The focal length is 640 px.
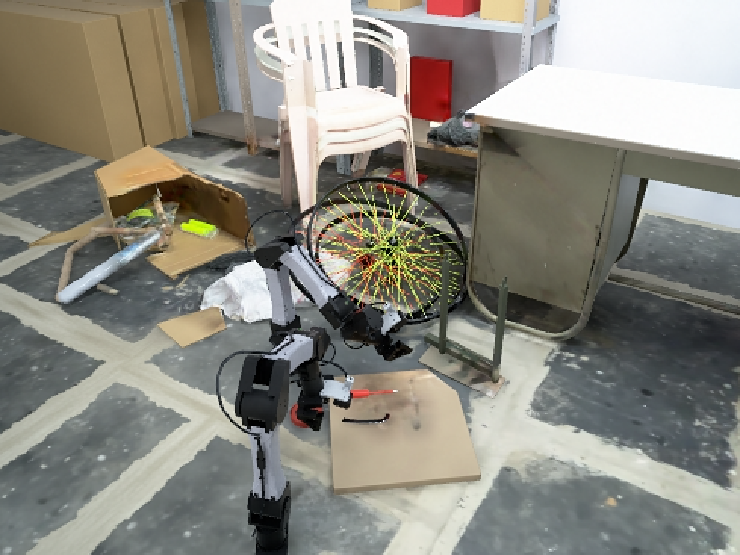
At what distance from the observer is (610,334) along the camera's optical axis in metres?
2.10

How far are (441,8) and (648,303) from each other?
57.05 inches

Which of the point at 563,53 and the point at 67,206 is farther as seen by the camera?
the point at 67,206

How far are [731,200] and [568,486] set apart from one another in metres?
1.69

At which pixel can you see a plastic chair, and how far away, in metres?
(300, 112), 2.382 metres

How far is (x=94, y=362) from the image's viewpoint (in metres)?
2.06

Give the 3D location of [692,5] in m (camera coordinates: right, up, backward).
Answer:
(1.232, 1.041, -2.390)

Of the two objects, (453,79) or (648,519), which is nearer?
(648,519)

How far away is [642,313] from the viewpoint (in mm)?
2198

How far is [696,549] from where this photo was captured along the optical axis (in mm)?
1448

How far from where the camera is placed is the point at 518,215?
1.89m

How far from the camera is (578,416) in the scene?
5.909 feet

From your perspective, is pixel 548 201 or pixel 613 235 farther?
pixel 613 235

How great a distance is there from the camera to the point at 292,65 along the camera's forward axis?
2285mm

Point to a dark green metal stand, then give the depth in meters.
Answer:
(453,362), 2.002 meters

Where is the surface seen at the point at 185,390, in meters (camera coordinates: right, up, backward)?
(-0.546, -0.335, -1.937)

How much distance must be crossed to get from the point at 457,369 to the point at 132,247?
4.298ft

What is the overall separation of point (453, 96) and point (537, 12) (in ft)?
2.27

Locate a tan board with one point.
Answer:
(418, 431)

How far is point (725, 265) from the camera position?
2.45m
